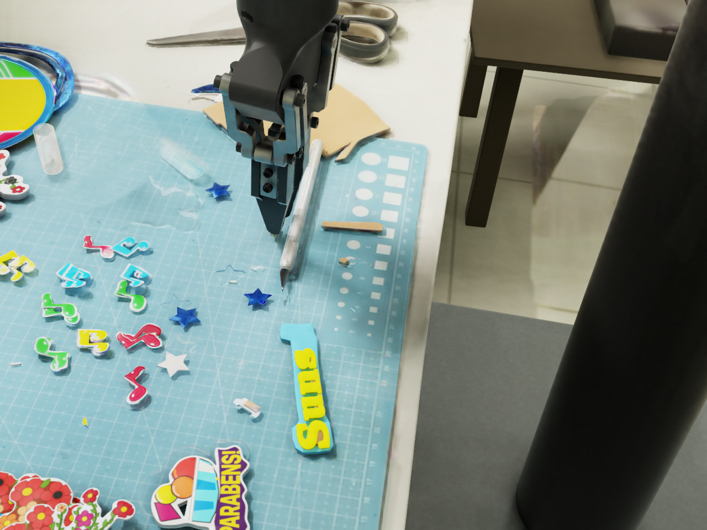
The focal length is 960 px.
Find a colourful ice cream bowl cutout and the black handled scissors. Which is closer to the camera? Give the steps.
Colourful ice cream bowl cutout: at (188, 480), depth: about 42.9 cm
Black handled scissors: at (371, 27), depth: about 72.6 cm
Comparison: 42.9 < 72.6
Answer: colourful ice cream bowl cutout
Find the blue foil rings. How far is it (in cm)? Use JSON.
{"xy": [68, 93], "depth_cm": 64.0}
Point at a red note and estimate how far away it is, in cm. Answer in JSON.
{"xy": [131, 399], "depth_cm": 46.0}
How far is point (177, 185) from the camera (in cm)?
58.7
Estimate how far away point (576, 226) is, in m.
1.771
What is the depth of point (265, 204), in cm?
53.1
